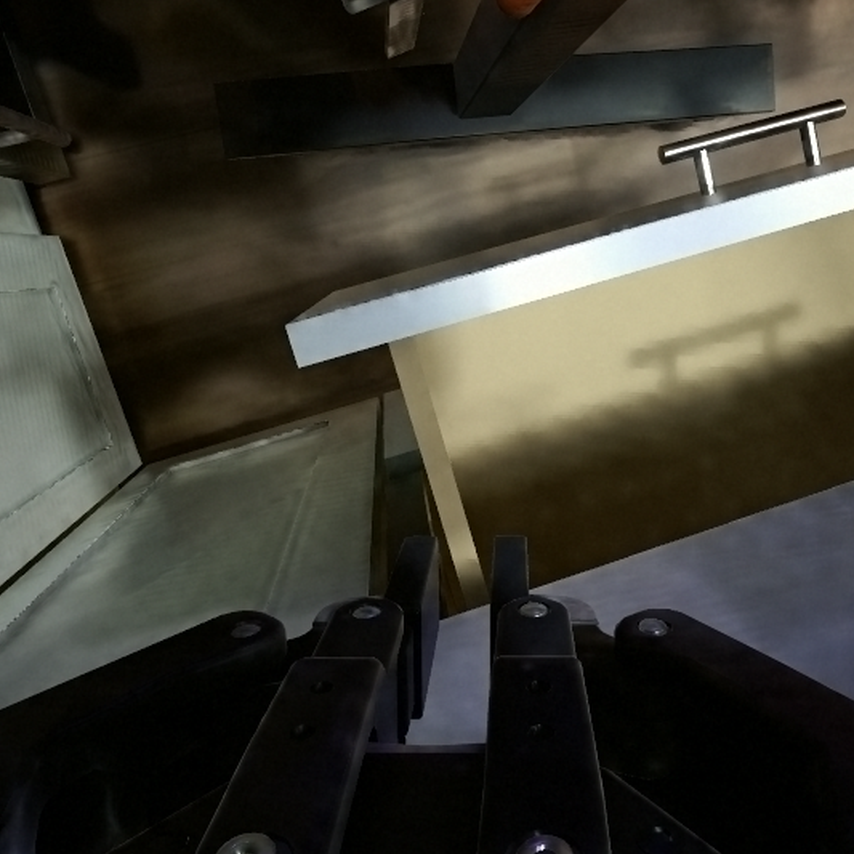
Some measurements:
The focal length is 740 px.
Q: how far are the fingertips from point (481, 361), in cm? 42.4 cm
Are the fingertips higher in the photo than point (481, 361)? no
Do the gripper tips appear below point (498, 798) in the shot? no
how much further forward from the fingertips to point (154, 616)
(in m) 0.266 m
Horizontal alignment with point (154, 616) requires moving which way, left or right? left
